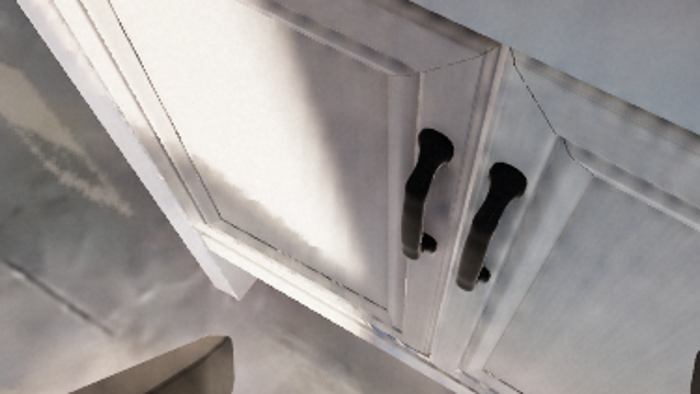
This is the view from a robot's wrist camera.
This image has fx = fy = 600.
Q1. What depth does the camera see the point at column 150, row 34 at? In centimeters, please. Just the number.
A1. 39.2

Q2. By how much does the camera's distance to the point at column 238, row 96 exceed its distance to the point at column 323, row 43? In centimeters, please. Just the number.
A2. 9.9

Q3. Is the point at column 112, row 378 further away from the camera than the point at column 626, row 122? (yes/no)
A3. no

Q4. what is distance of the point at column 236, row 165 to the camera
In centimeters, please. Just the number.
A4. 48.6

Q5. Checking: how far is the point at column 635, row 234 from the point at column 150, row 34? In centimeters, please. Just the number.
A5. 30.4

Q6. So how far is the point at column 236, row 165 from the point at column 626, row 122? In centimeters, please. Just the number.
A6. 33.7

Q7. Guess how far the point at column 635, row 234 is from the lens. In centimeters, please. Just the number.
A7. 25.7

